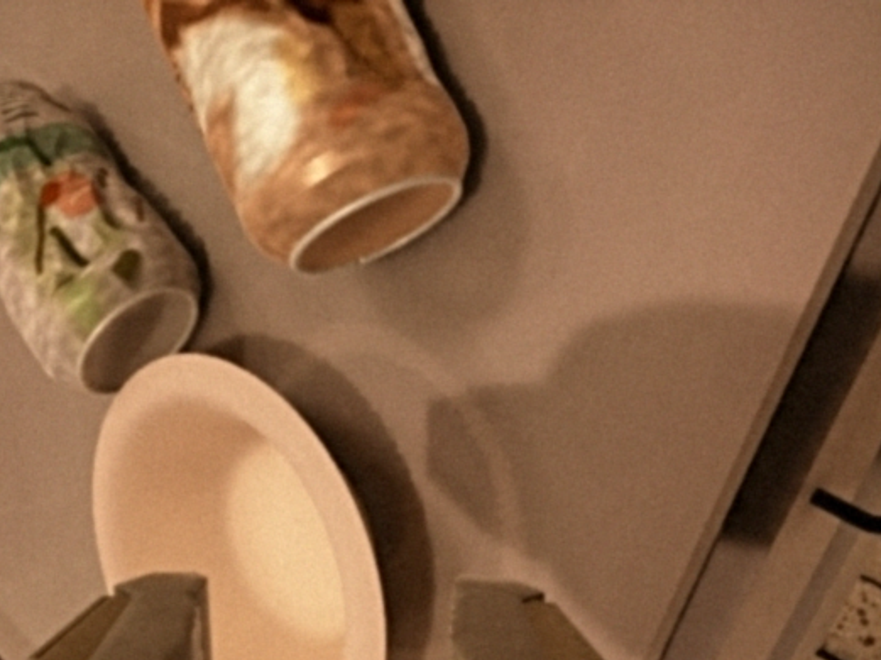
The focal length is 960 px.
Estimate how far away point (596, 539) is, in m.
0.265
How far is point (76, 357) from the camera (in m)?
0.320
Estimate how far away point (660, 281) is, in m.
0.237
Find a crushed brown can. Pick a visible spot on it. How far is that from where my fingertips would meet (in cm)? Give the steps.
Where the fingertips would meet: pixel (332, 600), depth ~ 17.6 cm
Crushed brown can: pixel (342, 126), depth ~ 22.6 cm
Forward = object depth - fingertip depth = 22.6 - 17.6 = 5.0 cm
Right of the fingertips ~ 0.0 cm
Down from the fingertips ~ -10.1 cm
Straight-line distance = sqrt(forward**2 + right**2 + down**2) = sqrt(5.0**2 + 0.0**2 + (-10.1)**2) = 11.3 cm
